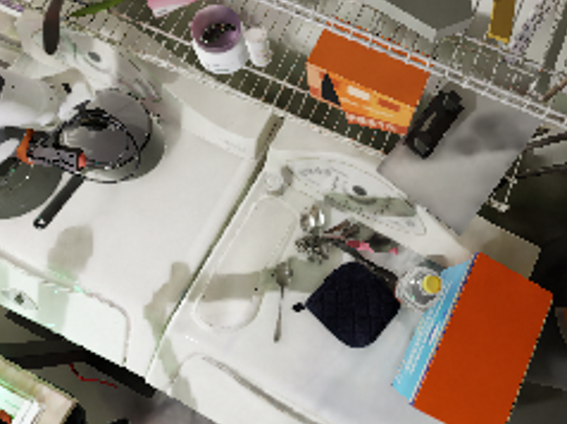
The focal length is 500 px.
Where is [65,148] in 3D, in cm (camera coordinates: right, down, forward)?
(-38.0, -11.9, 97.6)

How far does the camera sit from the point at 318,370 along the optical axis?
1170 mm

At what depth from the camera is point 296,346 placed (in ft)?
3.885

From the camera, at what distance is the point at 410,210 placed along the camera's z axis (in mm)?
1120

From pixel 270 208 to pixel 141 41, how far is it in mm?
494

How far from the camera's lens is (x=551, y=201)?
153.2cm

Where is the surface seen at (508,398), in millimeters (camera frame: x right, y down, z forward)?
(398, 327, 857)

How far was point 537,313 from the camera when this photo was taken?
0.880 m

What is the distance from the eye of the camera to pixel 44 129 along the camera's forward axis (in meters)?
0.951

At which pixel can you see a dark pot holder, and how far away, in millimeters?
[370,313], 1171 millimeters

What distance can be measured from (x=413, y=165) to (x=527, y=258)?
16.85 inches

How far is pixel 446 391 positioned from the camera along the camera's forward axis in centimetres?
85.3

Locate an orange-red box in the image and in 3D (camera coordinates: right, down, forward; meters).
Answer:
(487,363), at (0.363, 0.266, 0.863)

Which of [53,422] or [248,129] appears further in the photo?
[53,422]

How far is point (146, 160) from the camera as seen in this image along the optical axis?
4.035 ft

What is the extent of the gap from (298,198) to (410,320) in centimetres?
39.6

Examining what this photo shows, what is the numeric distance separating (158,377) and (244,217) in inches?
16.16
